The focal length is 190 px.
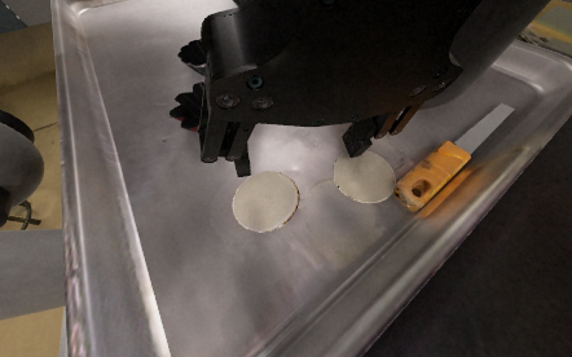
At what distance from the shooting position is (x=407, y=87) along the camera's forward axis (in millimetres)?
66

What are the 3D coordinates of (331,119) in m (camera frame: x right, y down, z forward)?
(0.019, -0.024, 0.075)

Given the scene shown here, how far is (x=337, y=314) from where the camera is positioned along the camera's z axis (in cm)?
9.2

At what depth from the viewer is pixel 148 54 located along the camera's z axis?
253 mm

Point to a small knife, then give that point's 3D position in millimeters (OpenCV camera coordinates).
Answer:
(430,167), at (102, -8, 128)

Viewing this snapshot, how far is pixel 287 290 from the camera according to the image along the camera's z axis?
109mm

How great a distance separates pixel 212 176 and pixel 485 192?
0.17m

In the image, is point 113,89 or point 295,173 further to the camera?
point 113,89

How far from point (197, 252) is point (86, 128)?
0.14 meters

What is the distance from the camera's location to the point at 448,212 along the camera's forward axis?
10.5 cm

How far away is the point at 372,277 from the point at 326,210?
4.5 centimetres

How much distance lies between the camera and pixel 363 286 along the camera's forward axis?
0.10m

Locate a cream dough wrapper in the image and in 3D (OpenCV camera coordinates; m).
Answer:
(353, 181), at (0.050, 0.002, 0.137)

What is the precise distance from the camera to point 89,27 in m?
0.31

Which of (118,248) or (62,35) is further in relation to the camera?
(62,35)

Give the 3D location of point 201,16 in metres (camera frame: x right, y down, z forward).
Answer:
(-0.136, -0.269, 0.313)

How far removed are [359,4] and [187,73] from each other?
0.25 metres

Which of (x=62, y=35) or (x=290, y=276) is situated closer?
(x=290, y=276)

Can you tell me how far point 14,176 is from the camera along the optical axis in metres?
0.26
